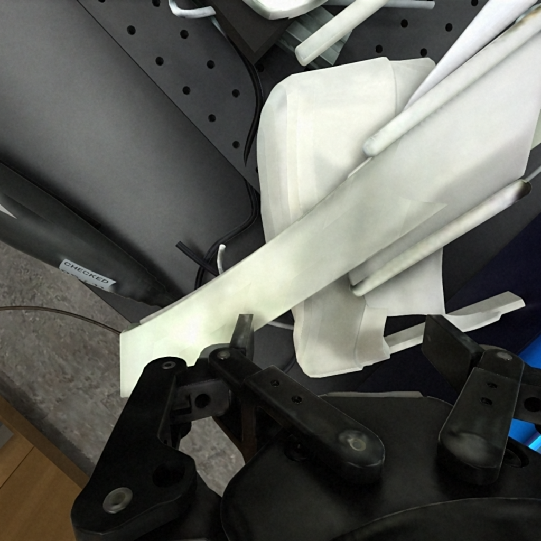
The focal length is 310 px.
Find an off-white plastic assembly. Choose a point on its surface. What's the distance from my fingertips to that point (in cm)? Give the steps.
Where the fingertips would meet: pixel (332, 320), depth ~ 17.1 cm
Off-white plastic assembly: pixel (334, 237), depth ~ 15.7 cm
Ahead = object depth - fingertip depth = 15.7 - 17.1 = -1.4 cm
Right of the fingertips ~ -0.2 cm
Down from the fingertips ~ -4.4 cm
Straight-line distance = sqrt(ahead**2 + right**2 + down**2) = sqrt((-1.4)**2 + (-0.2)**2 + (-4.4)**2) = 4.6 cm
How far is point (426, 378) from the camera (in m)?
0.260
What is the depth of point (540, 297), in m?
0.233
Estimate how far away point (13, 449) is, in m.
0.917
